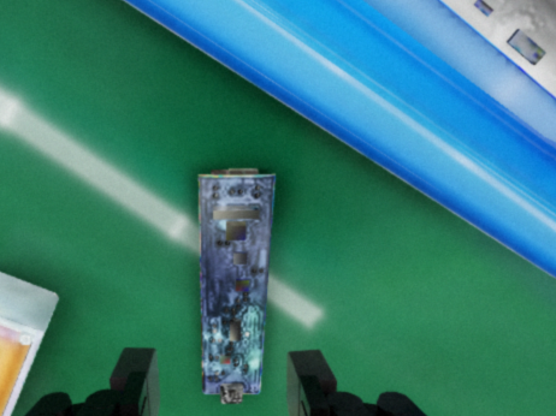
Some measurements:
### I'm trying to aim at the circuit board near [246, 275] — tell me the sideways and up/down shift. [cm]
0.9 cm to the right / 1.4 cm up.

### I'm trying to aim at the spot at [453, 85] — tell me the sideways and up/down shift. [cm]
5.5 cm to the right / 7.2 cm up.

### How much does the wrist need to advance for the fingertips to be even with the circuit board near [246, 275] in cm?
About 4.4 cm.

